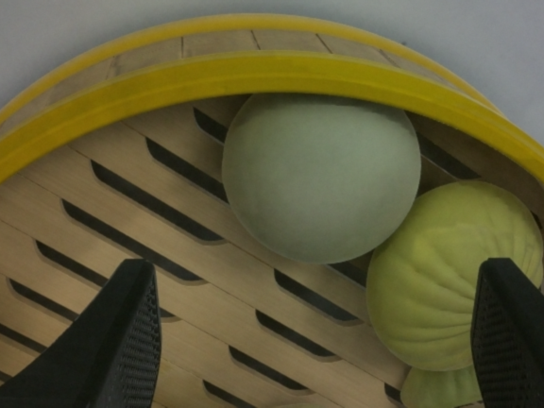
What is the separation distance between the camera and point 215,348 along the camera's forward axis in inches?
10.21

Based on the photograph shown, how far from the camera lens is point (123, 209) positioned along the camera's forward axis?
0.789 ft

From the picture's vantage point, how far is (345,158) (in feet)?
0.65

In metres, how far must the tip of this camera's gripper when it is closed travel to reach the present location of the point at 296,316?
0.09

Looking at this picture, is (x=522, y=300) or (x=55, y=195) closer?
(x=522, y=300)

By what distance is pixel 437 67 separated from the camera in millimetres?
248

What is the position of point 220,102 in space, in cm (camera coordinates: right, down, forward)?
(-1.4, -2.7, 23.2)

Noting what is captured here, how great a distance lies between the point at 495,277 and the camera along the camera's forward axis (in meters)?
0.16

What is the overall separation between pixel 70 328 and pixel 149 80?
0.07m

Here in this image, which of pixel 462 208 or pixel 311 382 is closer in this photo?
pixel 462 208

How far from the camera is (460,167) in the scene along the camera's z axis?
10.84 inches

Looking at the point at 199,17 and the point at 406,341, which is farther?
the point at 199,17

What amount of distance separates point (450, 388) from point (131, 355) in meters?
0.13

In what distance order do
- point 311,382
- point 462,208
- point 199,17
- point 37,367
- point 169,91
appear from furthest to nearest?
point 311,382 → point 199,17 → point 462,208 → point 169,91 → point 37,367

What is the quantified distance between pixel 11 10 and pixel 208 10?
2.16 inches

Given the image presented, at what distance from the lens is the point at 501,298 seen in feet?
0.50

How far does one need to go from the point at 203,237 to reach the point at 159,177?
0.04 m

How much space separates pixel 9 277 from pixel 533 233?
5.68 inches

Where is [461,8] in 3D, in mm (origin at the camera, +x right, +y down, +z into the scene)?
(56, -58, 257)

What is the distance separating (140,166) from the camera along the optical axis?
0.776ft

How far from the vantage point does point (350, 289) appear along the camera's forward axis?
25.7 centimetres

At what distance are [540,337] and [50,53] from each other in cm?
16.7

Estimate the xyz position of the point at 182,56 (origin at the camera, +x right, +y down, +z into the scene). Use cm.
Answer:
(-2.2, -3.6, 21.3)

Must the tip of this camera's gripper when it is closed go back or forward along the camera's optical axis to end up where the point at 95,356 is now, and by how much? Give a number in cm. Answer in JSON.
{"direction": "back", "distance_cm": 3.9}

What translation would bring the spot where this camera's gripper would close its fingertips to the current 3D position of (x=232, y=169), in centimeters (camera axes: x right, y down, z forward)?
(-1.9, -2.9, 3.5)

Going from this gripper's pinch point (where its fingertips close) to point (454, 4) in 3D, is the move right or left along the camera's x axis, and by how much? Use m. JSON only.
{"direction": "right", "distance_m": 0.045}

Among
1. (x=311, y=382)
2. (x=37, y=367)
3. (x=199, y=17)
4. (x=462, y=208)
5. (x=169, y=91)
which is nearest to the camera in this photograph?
(x=37, y=367)
